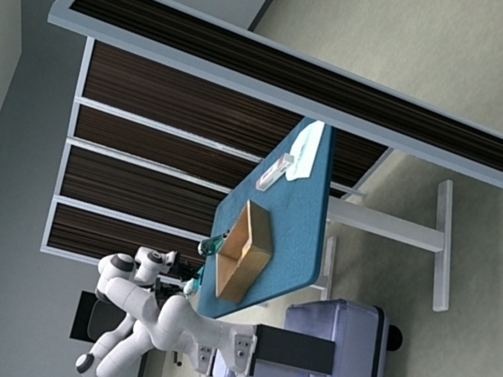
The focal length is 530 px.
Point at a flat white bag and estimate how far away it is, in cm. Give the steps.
Location: (302, 164)
Endpoints: (295, 178), (311, 123)
Span in pixels = sqrt((311 - 295)^2 + (178 - 123)^2) = 57 px
Real span ≈ 23.6 cm
Depth = focal length * real span / span in pixels = 530 * 23.6 / 57 = 219.4 cm
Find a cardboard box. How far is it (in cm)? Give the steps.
Location: (251, 224)
Endpoints: (219, 298), (269, 212)
Span in pixels = sqrt((269 - 219)^2 + (298 - 212)^2) = 99 px
Real span ≈ 45.1 cm
Depth = focal length * real span / span in pixels = 530 * 45.1 / 99 = 241.4 cm
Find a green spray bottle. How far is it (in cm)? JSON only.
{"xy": [205, 249], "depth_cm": 304.5}
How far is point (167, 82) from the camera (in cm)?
256.7
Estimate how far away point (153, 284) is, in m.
2.627
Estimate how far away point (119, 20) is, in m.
1.215
